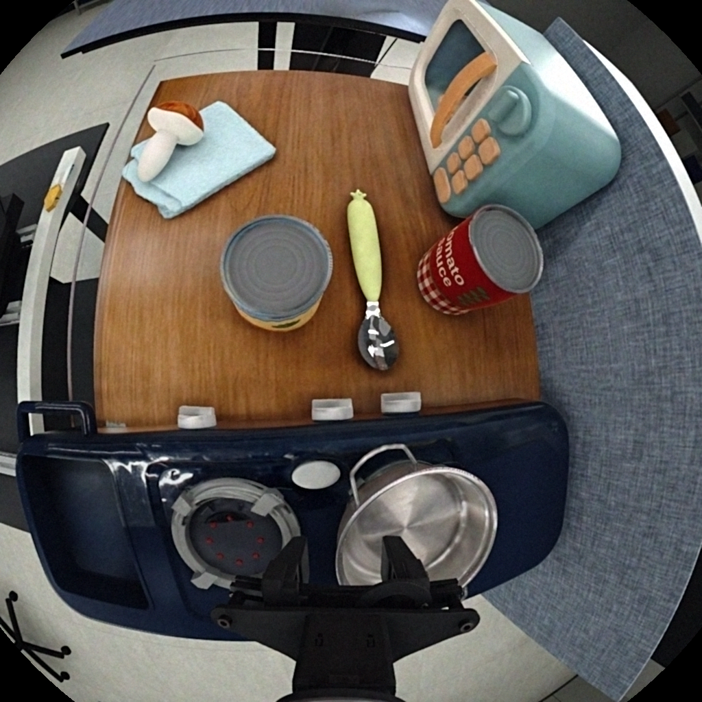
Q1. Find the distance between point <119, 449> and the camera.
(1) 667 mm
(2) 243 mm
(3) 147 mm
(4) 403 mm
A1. (3) 147 mm

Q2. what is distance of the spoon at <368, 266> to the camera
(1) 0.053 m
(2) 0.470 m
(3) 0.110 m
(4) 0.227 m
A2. (4) 0.227 m

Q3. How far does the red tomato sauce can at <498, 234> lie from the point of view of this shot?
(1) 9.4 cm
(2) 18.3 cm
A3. (2) 18.3 cm

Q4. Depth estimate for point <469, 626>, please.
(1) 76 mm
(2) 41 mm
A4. (1) 76 mm

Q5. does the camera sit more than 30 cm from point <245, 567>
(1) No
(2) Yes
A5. (1) No

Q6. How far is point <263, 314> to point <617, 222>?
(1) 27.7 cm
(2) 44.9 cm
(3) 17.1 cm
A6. (1) 27.7 cm

